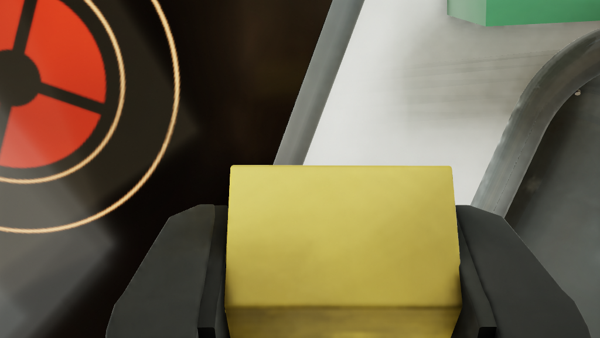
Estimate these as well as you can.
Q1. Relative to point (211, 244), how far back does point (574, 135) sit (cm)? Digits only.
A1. 14

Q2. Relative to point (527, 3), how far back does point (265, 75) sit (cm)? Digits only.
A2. 4

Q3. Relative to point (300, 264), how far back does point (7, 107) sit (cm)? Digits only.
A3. 7

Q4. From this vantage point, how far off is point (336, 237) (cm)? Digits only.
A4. 12

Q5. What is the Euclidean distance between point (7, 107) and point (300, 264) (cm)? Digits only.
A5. 11

